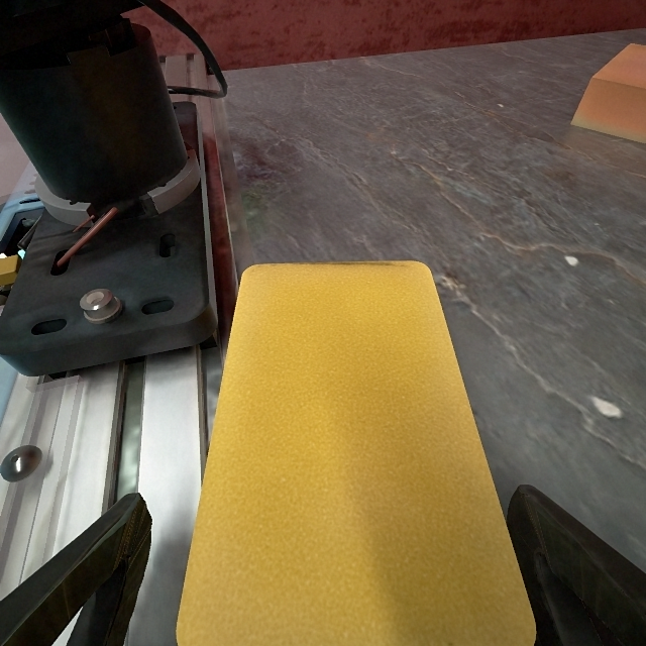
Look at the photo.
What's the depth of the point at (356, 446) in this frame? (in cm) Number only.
9.6
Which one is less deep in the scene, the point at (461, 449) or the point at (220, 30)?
point at (461, 449)
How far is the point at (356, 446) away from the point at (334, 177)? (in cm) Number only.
18.5
